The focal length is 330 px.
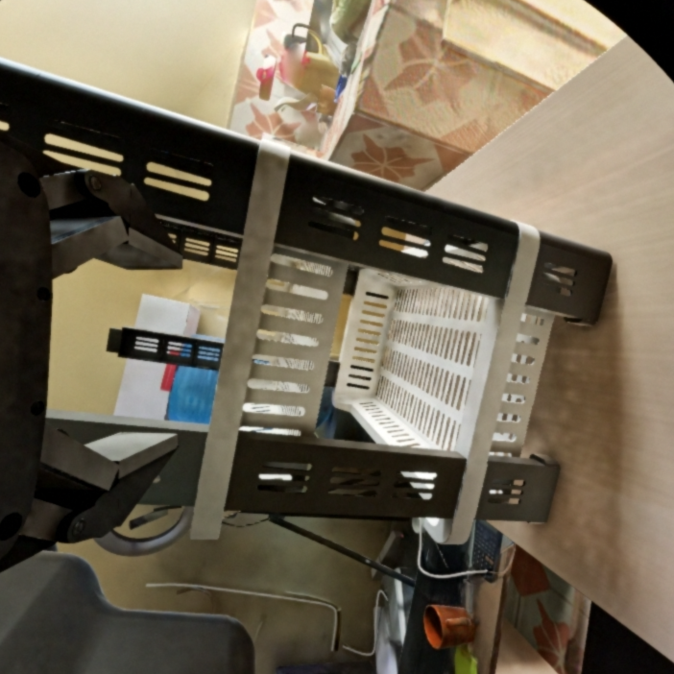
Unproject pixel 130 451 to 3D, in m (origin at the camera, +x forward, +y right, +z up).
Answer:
(0.122, -0.076, -0.042)

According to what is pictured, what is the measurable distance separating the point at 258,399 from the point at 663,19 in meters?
0.251

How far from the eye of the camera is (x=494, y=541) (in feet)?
2.507

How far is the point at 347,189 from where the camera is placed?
222mm

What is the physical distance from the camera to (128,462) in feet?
0.380

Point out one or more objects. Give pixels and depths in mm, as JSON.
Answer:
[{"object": "white basket", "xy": [288, 375], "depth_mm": 251}, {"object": "yellow container", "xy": [293, 51], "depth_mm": 975}, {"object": "corner post", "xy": [364, 191], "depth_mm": 226}]

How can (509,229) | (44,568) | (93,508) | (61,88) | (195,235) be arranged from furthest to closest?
(195,235), (44,568), (509,229), (61,88), (93,508)

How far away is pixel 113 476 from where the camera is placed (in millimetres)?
109

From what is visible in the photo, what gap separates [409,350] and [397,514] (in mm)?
325

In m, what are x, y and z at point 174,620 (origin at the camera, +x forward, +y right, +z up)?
(0.291, -0.141, -0.246)

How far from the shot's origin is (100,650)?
250 mm

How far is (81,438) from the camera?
20.2 cm

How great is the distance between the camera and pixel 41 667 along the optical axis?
221 mm

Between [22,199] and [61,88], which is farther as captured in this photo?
[61,88]

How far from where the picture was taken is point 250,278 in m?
0.214

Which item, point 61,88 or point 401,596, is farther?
point 401,596

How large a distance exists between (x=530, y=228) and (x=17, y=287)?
309 mm

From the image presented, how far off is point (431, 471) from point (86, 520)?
9.16 inches
